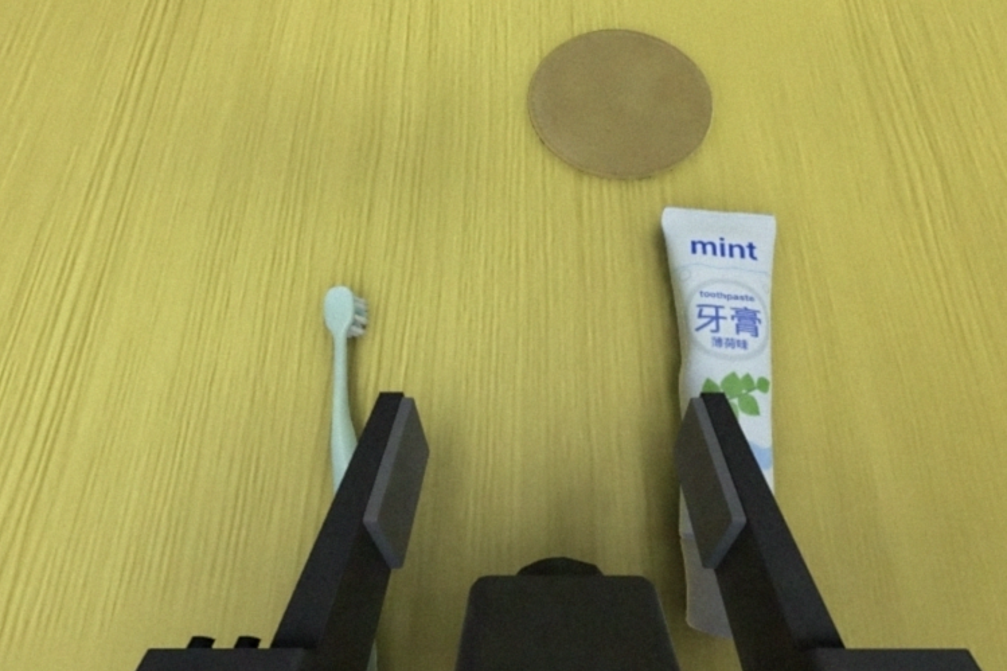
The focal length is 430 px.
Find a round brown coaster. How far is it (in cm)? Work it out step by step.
Pixel: (600, 106)
Edges: (527, 104), (713, 104)
Size in the image = 713 - 527 = 186 px
Physical size: about 10.0 cm
Distance = focal length * physical size / size in the image = 430 * 10.0 / 186 = 23.1 cm
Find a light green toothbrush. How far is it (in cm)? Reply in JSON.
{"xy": [340, 307], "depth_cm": 18.4}
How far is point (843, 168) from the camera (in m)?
0.224
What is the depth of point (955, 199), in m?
0.219
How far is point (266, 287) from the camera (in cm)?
20.3
